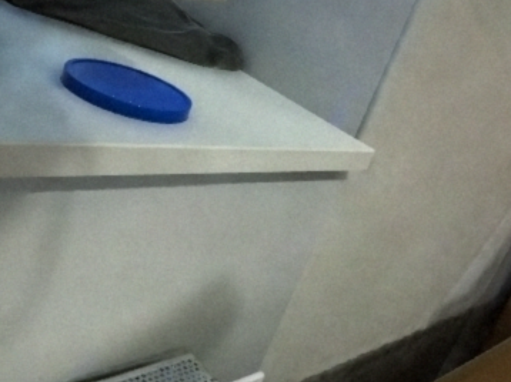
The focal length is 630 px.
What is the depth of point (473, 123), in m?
0.629
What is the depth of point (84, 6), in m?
0.504
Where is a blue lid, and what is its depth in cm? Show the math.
Position in the image: (136, 87)
Endpoints: (63, 70), (189, 112)
Size in the image = sqrt((189 - 63)^2 + (112 - 70)^2) = 133 px
Actual size: about 7.5 cm
Depth = focal length * actual size / size in the image = 630 * 7.5 / 133 = 35.5 cm
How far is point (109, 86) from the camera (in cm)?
36.1
